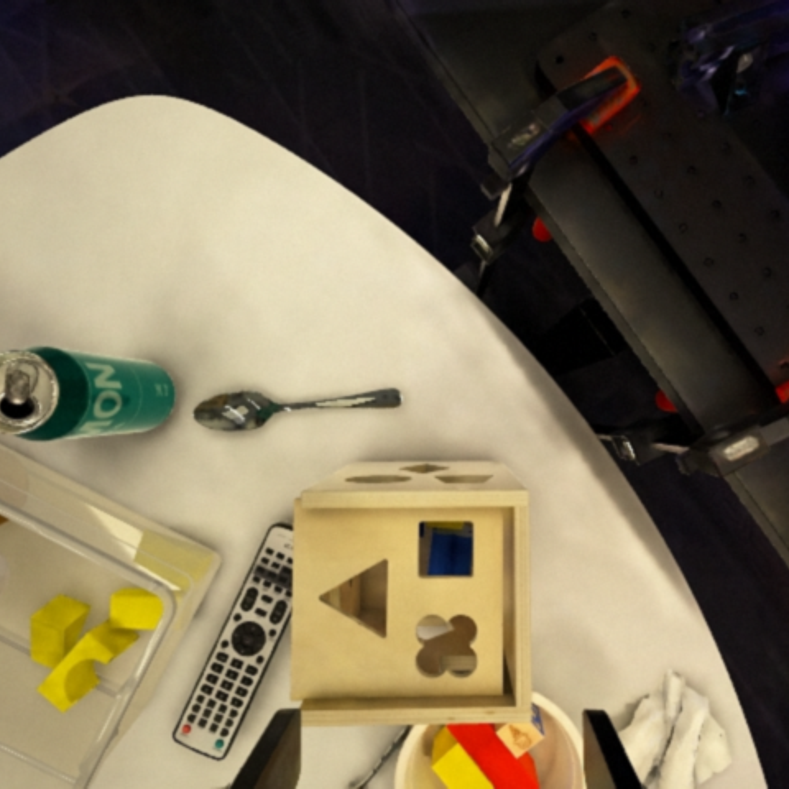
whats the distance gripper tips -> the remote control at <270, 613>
29.3cm.
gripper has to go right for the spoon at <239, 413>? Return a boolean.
False
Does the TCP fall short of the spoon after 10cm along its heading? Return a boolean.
True
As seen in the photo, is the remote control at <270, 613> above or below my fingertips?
Above.
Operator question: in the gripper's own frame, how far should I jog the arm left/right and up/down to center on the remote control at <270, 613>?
15.8cm left and 7.5cm down.
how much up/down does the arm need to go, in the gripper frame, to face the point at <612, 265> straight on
19.0cm up.
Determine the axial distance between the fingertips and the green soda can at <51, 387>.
13.6cm.
